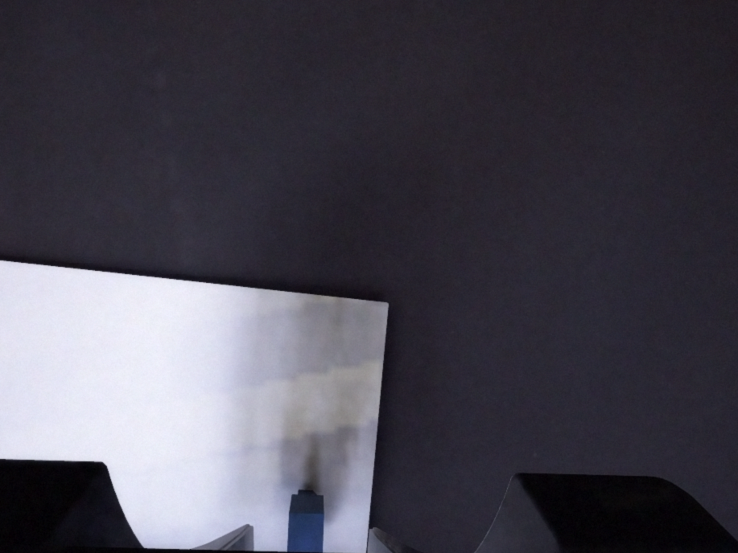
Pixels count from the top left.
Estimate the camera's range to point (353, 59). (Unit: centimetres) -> 19.9 centimetres
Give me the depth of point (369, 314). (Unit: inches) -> 7.0 inches
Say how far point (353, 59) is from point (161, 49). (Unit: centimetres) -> 9.0 centimetres
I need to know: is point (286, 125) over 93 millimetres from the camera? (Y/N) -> Y
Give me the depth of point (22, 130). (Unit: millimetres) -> 176 millimetres
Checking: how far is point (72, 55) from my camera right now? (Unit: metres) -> 0.183 metres
